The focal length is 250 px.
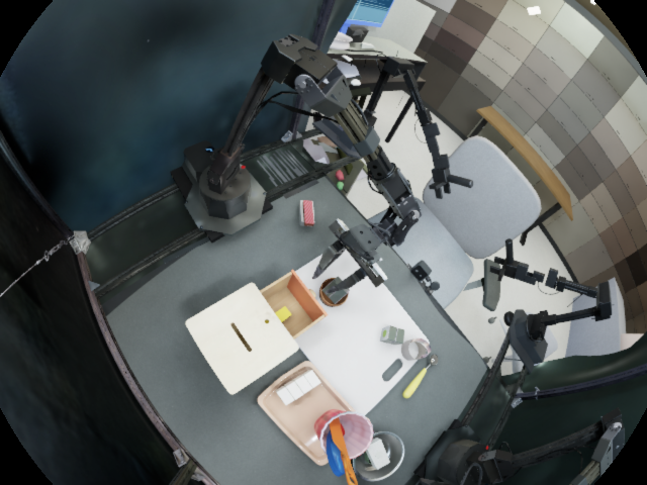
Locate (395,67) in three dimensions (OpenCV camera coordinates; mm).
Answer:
(194, -471, 538)

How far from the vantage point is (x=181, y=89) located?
458 millimetres

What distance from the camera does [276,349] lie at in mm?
400

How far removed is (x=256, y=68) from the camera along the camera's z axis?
49.7 cm

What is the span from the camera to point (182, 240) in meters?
0.534

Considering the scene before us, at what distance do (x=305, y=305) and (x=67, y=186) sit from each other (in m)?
0.613

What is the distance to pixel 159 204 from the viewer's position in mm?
578

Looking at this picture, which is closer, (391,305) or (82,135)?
(82,135)

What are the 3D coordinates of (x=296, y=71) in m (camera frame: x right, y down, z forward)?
(-0.033, -0.211, 0.257)

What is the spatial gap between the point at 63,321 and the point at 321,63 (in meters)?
0.593

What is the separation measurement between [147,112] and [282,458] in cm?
80.7

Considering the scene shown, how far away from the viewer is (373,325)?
577 mm

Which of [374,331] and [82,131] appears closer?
[82,131]

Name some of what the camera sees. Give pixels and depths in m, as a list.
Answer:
- silver metal biscuit cutter (422, 351): 0.557 m
- wooden box (241, 358): 0.376 m
- orange utensil (339, 435): 0.369 m
- blue utensil (333, 459): 0.298 m

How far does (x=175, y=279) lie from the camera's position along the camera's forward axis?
1.658ft

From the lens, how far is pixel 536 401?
477 mm

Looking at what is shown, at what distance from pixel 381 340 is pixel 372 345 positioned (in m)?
0.025
